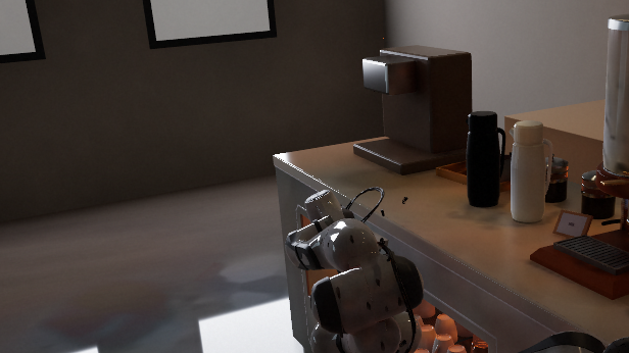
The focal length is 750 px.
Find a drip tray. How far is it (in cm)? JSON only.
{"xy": [590, 246], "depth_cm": 168.6}
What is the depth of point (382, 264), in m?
1.42
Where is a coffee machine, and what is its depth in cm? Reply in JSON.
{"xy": [423, 86], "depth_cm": 251.4}
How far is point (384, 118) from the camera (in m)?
2.81
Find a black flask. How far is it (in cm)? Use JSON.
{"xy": [479, 144], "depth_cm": 205.8}
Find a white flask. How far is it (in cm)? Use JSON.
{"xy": [531, 175], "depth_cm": 192.2}
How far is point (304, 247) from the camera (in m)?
1.61
